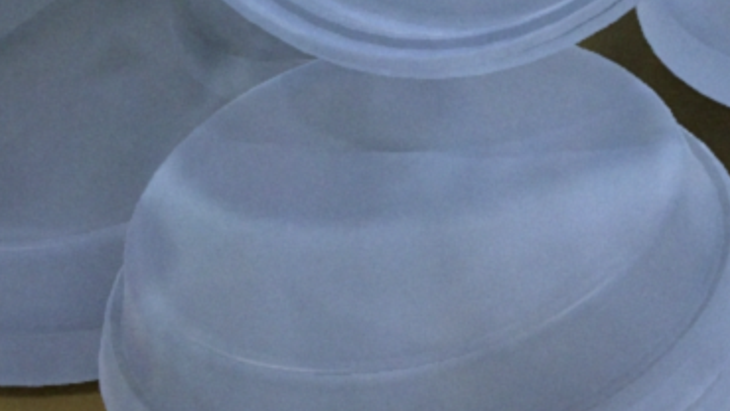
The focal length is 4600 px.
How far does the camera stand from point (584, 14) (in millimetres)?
561

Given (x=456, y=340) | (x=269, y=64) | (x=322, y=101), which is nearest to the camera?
(x=456, y=340)

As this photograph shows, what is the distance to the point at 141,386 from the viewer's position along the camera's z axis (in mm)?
564

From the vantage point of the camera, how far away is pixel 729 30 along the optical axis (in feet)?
2.12

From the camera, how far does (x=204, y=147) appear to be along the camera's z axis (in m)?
0.58

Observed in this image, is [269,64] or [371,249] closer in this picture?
[371,249]

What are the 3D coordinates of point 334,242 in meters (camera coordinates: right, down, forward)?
(-0.004, 0.004, 0.561)

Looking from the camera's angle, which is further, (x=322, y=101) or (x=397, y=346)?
(x=322, y=101)

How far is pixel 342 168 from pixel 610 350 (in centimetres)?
4.8

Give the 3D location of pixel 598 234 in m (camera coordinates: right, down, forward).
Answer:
(0.028, 0.003, 0.552)

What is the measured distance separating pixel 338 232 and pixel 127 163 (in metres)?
0.08

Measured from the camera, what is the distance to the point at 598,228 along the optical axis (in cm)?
55.3

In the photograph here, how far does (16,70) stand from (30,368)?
0.177 ft

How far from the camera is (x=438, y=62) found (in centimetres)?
56.6

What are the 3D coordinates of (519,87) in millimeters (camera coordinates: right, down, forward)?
(20, -15, 580)

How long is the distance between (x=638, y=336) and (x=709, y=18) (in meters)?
0.11

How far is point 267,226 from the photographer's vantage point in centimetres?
56.7

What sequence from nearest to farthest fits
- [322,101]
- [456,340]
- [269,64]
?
1. [456,340]
2. [322,101]
3. [269,64]

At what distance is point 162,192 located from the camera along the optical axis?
0.58m

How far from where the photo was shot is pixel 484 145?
571 millimetres

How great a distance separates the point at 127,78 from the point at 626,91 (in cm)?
10.5
